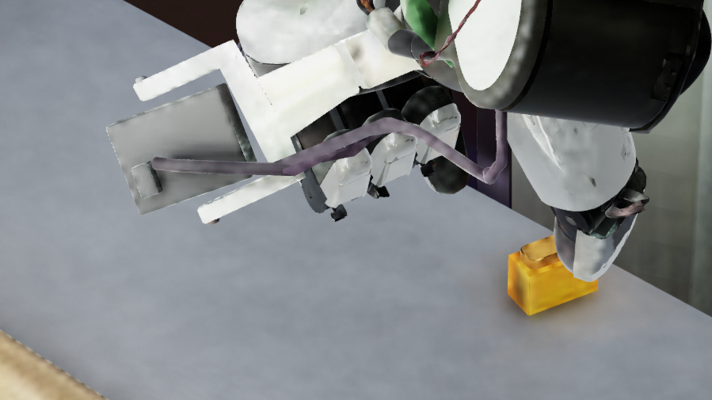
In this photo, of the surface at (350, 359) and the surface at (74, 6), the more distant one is the surface at (74, 6).
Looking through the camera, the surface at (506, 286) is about 1.21 m away.
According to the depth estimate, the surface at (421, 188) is 1.26 m from the camera.
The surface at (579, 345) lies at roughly 1.18 m from the camera.
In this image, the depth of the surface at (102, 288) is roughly 1.22 m.
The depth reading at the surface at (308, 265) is 1.23 m.
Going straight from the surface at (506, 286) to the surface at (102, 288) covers 0.16 m.
